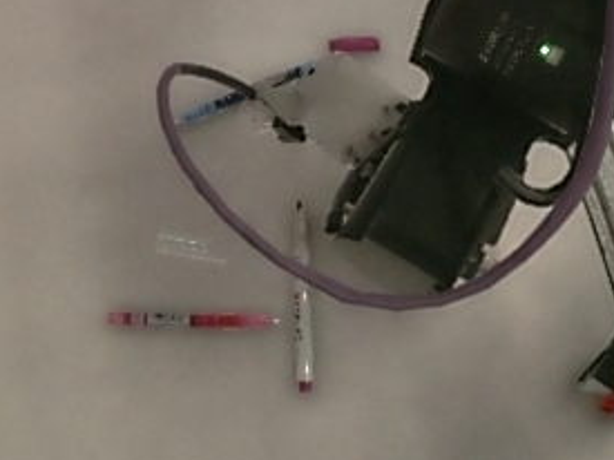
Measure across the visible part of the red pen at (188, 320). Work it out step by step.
Real size ≈ 12.2 cm
Edges: (107, 320), (280, 320)
Size in the image = 280 - 107 = 173 px
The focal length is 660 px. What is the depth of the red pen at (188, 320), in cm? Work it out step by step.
Distance from the camera = focal length * real size / size in the image = 660 * 12.2 / 173 = 46.5 cm
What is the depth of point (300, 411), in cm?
42.1
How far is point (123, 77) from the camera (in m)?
0.54
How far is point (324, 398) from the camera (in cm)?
42.4
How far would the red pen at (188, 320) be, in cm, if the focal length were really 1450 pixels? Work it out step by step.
Distance from the camera = focal length * real size / size in the image = 1450 * 12.2 / 173 = 102.3 cm
